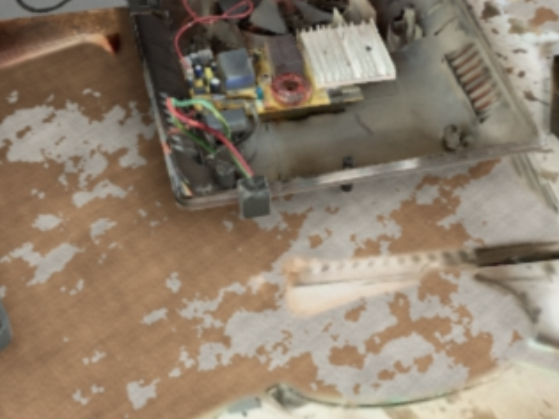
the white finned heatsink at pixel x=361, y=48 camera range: 94 cm
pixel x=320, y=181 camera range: 81 cm
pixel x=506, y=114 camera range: 87 cm
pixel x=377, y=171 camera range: 82 cm
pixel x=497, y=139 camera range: 87 cm
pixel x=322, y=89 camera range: 92 cm
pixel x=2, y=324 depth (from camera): 78 cm
